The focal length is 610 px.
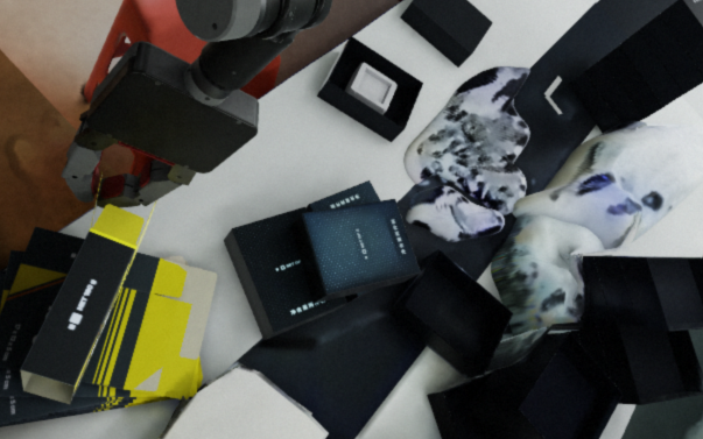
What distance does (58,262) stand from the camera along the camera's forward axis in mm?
809

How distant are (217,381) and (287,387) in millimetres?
135

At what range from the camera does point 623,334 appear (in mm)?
1041

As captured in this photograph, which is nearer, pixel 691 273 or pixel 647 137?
pixel 691 273

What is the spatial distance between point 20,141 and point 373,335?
1171 millimetres

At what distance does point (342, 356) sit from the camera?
3.155 ft

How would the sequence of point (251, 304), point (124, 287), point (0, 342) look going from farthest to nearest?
point (251, 304) > point (124, 287) > point (0, 342)

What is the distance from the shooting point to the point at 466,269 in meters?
1.128

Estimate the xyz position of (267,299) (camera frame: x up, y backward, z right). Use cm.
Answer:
(-11.7, -88.7, -12.2)

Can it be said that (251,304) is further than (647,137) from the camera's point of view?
No

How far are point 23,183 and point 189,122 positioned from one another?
1175 millimetres

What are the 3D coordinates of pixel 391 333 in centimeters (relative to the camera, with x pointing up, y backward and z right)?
(-19.1, -101.3, 6.6)

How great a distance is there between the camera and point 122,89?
576 millimetres

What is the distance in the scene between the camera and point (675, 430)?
3.423ft

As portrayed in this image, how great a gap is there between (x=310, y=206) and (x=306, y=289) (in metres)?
0.138

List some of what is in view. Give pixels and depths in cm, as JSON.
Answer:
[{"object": "open black box", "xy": [447, 312], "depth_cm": 107.1}]

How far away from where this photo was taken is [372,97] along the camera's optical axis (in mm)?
1141

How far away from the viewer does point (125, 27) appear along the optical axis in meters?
1.408
